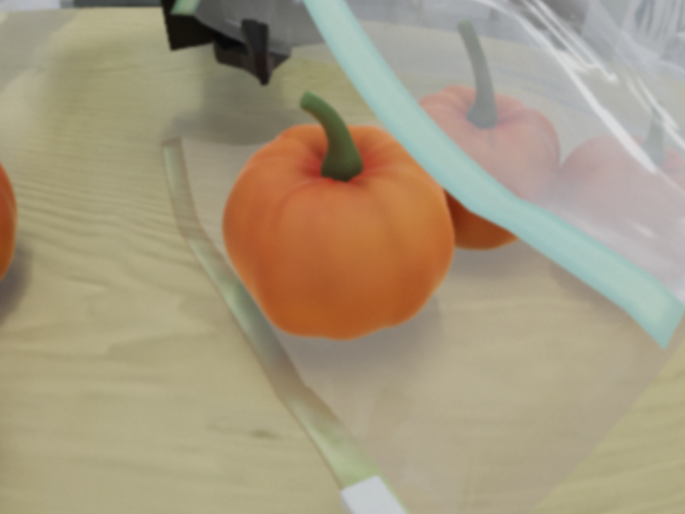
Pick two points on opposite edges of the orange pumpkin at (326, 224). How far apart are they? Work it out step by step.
Actual size ≈ 7.5 cm
Edges: (248, 160), (424, 306)
Size in pixels = sqrt((424 - 248)^2 + (306 - 160)^2) = 229 px
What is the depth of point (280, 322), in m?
0.14
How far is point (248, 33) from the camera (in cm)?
19.5
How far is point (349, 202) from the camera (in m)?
0.14
